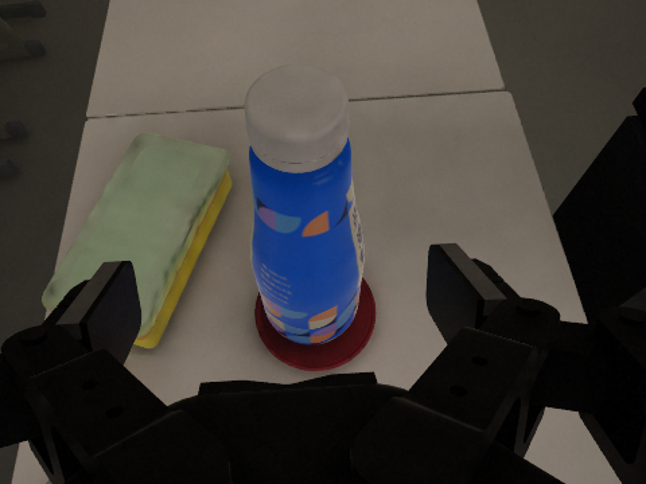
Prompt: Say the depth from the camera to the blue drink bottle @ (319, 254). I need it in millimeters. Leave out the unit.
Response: 249

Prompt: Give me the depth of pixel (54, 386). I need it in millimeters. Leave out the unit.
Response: 77

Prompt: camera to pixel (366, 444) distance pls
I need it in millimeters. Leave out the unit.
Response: 62

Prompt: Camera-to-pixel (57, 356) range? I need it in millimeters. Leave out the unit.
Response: 93

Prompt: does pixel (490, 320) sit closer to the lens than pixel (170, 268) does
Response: Yes

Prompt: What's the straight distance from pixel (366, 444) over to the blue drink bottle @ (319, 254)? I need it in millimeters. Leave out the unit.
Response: 188

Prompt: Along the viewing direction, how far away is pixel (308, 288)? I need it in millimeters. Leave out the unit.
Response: 271

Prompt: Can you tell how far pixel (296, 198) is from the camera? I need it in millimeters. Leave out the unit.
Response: 211

